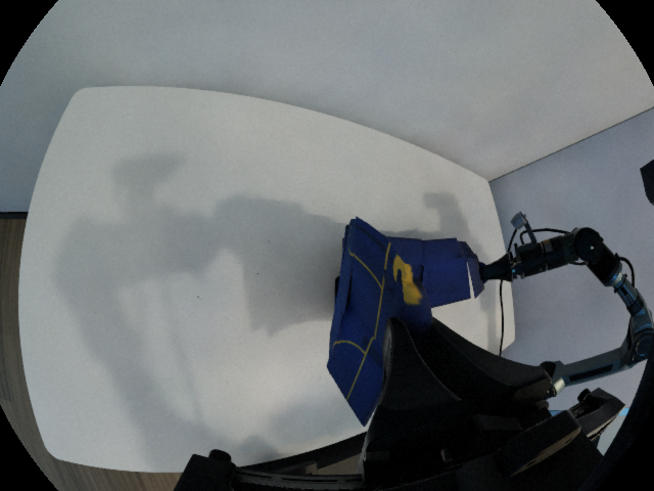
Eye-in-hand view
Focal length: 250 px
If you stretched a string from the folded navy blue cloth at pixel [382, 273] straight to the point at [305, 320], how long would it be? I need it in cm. 22
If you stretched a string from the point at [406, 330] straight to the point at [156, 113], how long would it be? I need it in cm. 44
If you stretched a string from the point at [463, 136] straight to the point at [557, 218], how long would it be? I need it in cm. 46
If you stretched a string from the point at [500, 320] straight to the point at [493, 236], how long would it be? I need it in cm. 27
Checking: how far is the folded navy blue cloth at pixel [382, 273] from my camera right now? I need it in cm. 15
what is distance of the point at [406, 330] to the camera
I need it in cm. 10
